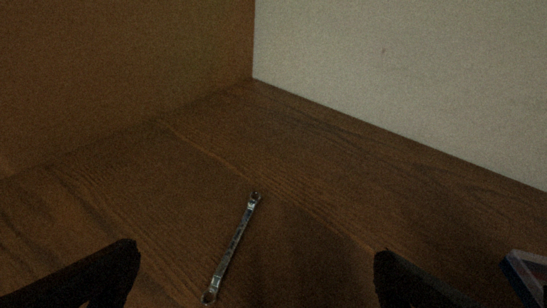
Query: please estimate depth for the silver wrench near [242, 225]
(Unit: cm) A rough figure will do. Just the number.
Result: 33
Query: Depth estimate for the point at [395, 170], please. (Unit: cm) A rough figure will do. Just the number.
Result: 47
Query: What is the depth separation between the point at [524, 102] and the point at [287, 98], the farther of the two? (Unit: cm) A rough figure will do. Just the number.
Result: 24
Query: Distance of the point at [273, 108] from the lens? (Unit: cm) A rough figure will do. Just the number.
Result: 61
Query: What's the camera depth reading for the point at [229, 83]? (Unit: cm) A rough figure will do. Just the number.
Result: 68
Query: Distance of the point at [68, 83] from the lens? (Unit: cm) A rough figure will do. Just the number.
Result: 37
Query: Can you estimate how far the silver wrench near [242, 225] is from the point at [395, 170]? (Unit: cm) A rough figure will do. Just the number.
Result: 32
